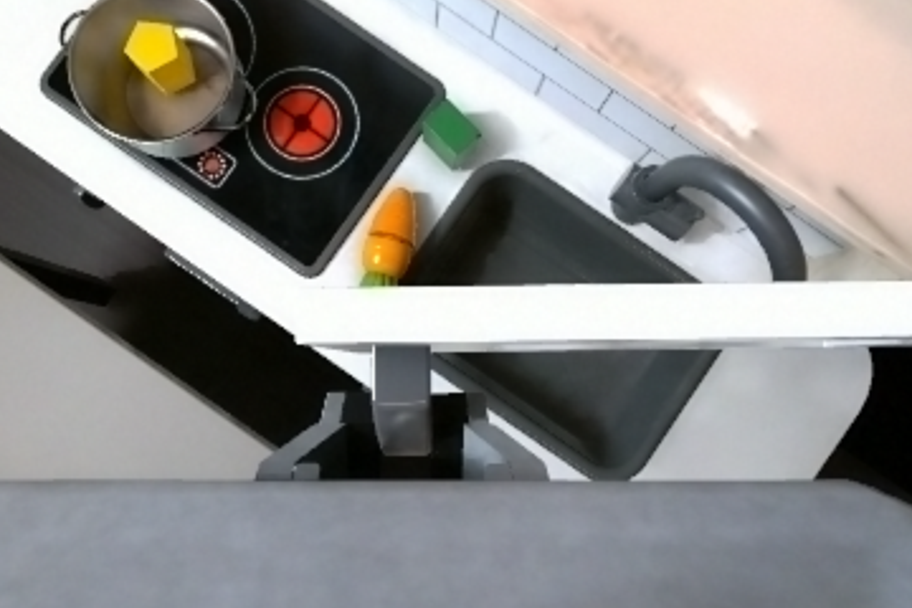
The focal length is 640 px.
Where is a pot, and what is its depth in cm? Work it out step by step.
Pixel: (171, 130)
Opposite edges: (82, 108), (230, 34)
Span in the image = √((230 - 82)² + (108 - 34)²) = 165 px
Physical span ≈ 11.9 cm
Depth = focal length × physical span / span in the image = 640 × 11.9 / 165 = 46.2 cm
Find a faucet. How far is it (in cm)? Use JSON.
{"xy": [763, 211], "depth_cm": 37.3}
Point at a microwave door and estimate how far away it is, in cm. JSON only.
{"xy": [553, 312], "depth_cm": 12.4}
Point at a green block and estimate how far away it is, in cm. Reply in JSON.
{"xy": [442, 133], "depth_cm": 47.8}
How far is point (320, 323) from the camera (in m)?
0.124
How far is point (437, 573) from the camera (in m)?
0.106
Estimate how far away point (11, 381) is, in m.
0.617
